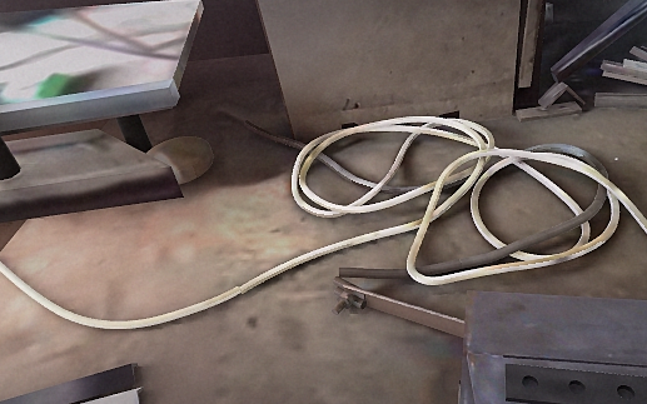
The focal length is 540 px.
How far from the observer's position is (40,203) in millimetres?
855

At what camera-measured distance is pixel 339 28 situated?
0.84 meters

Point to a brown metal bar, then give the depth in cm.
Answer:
(393, 305), 59.5 cm

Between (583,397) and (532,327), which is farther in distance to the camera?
(532,327)

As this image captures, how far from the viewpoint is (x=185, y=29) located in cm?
89.5

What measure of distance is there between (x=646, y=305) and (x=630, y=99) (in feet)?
1.81

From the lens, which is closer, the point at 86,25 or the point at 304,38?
the point at 304,38

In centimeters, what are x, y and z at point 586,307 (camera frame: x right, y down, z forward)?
(22.5, 9.0, 44.8)

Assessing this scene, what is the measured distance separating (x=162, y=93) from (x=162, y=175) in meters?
0.21

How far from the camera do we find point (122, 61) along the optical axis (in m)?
0.81

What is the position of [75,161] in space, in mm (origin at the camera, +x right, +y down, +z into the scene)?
(-398, -64, 879)

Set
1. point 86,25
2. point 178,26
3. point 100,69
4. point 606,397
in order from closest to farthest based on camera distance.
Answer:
1. point 606,397
2. point 100,69
3. point 178,26
4. point 86,25

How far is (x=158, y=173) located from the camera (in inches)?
32.52

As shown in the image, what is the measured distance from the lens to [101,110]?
66.0cm

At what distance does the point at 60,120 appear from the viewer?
2.187ft

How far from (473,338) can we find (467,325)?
0.01 m

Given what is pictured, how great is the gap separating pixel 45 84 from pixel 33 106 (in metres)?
0.14

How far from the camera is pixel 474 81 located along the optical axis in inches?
34.63
